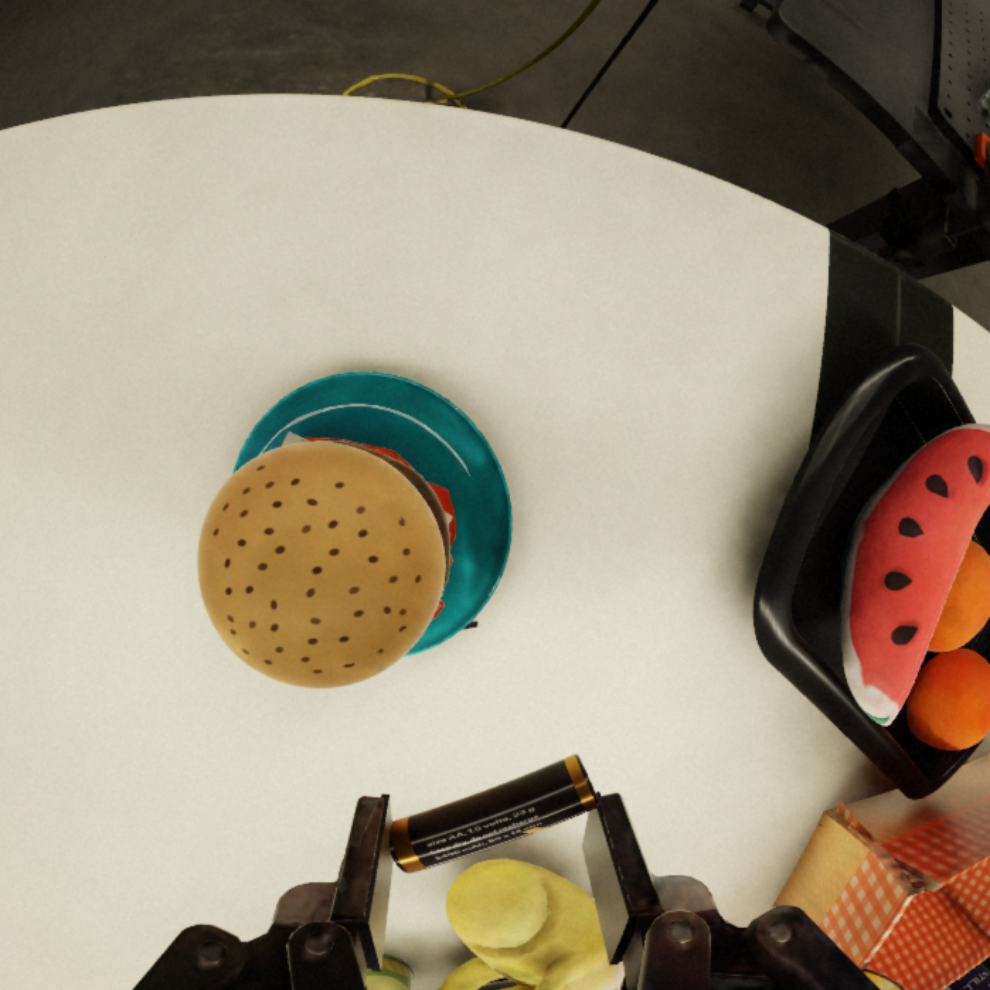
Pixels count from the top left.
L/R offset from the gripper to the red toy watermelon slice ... 156 mm to the right
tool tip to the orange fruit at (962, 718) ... 254 mm
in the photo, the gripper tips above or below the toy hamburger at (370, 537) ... below
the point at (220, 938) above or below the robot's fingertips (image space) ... below
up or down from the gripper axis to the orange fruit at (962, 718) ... down
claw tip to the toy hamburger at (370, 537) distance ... 74 mm
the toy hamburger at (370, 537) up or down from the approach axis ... up
